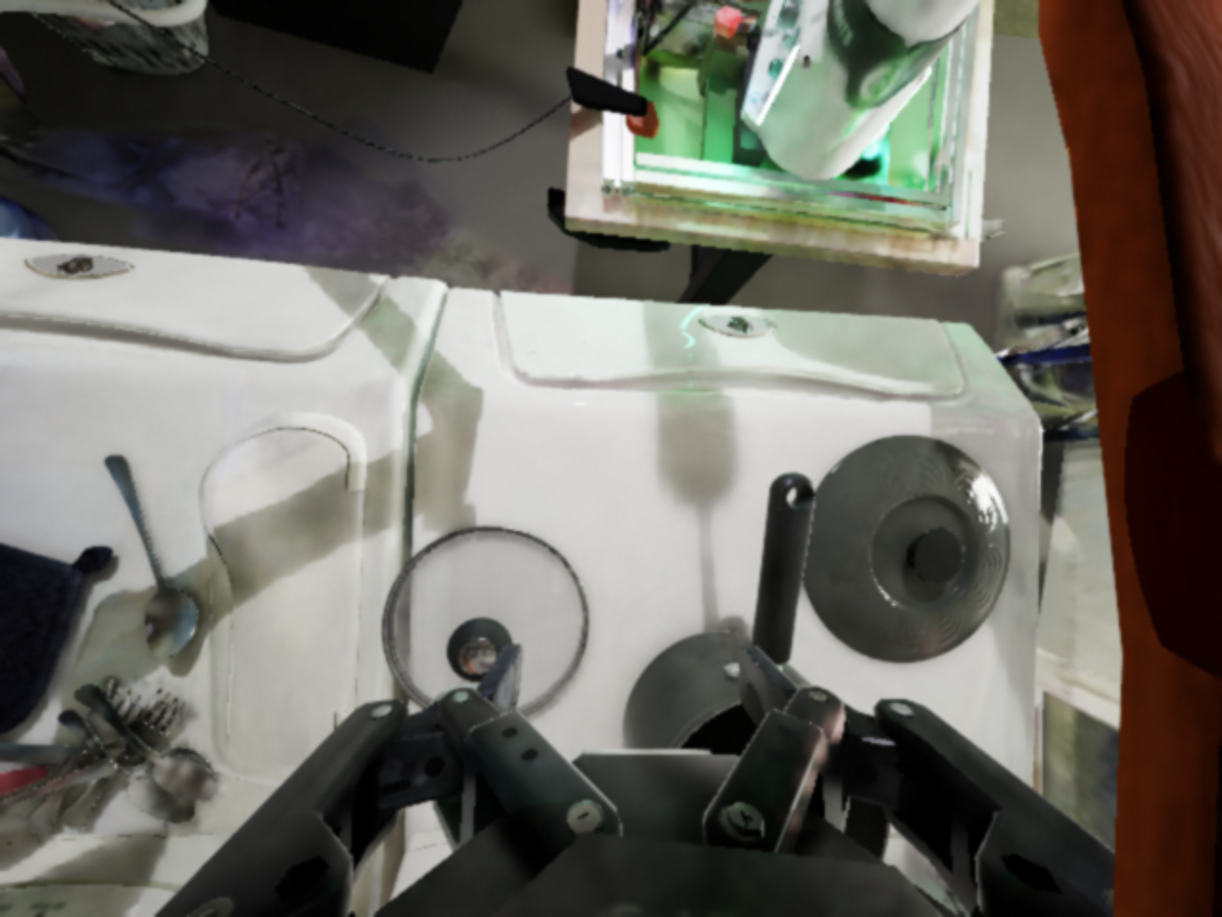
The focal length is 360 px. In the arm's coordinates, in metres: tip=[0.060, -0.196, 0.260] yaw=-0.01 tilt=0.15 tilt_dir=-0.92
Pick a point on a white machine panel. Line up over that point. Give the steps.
White machine panel: pixel (573, 327)
Going straight down, the gripper lands at: (599, 542)
Gap right in the image ≈ -0.026 m
Gap up in the image ≈ 0.229 m
Image right, in the arm's axes = (cos(yaw), sin(yaw)) = (cos(-0.01), sin(-0.01)) = (1.000, -0.010)
Image up, in the arm's axes = (-sin(yaw), cos(yaw)) = (0.010, 1.000)
Move = gap right · image right + gap up · image up = -0.026 · (1.000, -0.010) + 0.229 · (0.010, 1.000) = (-0.024, 0.229) m
Goal = tip + move = (0.060, -0.196) + (-0.024, 0.229) = (0.036, 0.033) m
Length of the move = √((-0.024)² + 0.229²) = 0.230 m
Lined up before moving (within 0.02 m)? 0.230 ≥ 0.02, so no
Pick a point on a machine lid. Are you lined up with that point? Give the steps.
Machine lid: pixel (296, 526)
Going straight down, the gripper lands at: (599, 542)
Gap right in the image ≈ -0.270 m
Gap up in the image ≈ 0.023 m
Image right, in the arm's axes = (cos(yaw), sin(yaw)) = (cos(-0.01), sin(-0.01)) = (1.000, -0.010)
Image up, in the arm's axes = (-sin(yaw), cos(yaw)) = (0.010, 1.000)
Move = gap right · image right + gap up · image up = -0.270 · (1.000, -0.010) + 0.023 · (0.010, 1.000) = (-0.270, 0.026) m
Goal = tip + move = (0.060, -0.196) + (-0.270, 0.026) = (-0.210, -0.170) m
Length of the move = √((-0.270)² + 0.026²) = 0.271 m
Lined up (within 0.02 m)? 0.271 ≥ 0.02, so no
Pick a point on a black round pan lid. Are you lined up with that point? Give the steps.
Black round pan lid: pixel (934, 575)
Going straight down, the gripper lands at: (599, 542)
Gap right in the image ≈ 0.326 m
Gap up in the image ≈ -0.032 m
Image right, in the arm's axes = (cos(yaw), sin(yaw)) = (cos(-0.01), sin(-0.01)) = (1.000, -0.010)
Image up, in the arm's axes = (-sin(yaw), cos(yaw)) = (0.010, 1.000)
Move = gap right · image right + gap up · image up = 0.326 · (1.000, -0.010) + (-0.032) · (0.010, 1.000) = (0.326, -0.035) m
Goal = tip + move = (0.060, -0.196) + (0.326, -0.035) = (0.386, -0.231) m
Length of the move = √(0.326² + (-0.035)²) = 0.328 m
Lined up (within 0.02 m)? 0.328 ≥ 0.02, so no
